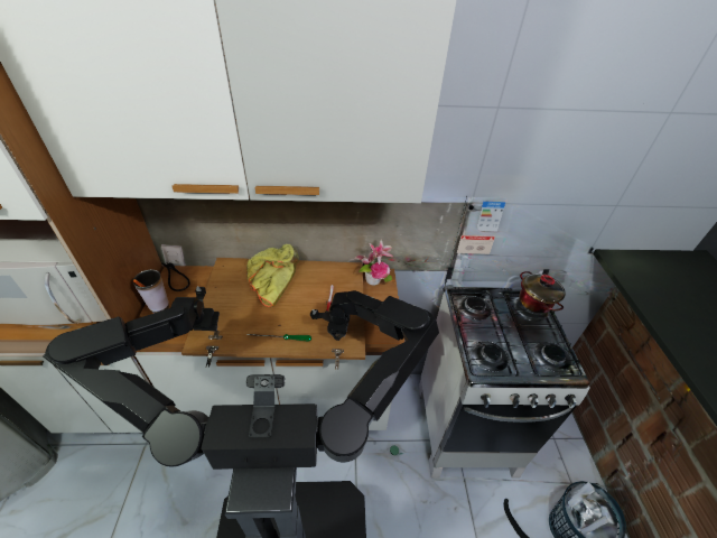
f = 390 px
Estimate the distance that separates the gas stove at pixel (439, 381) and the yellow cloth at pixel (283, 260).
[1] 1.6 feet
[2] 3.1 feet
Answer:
2
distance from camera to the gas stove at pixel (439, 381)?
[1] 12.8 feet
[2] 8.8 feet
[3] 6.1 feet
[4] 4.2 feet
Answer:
3
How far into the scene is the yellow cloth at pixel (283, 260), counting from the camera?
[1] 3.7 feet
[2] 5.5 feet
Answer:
2
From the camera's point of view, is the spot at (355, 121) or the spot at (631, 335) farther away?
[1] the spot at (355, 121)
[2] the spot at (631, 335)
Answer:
2
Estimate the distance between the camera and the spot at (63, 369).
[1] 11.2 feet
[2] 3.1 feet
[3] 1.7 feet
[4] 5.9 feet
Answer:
2
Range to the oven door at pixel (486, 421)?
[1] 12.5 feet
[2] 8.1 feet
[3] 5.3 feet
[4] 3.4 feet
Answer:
3
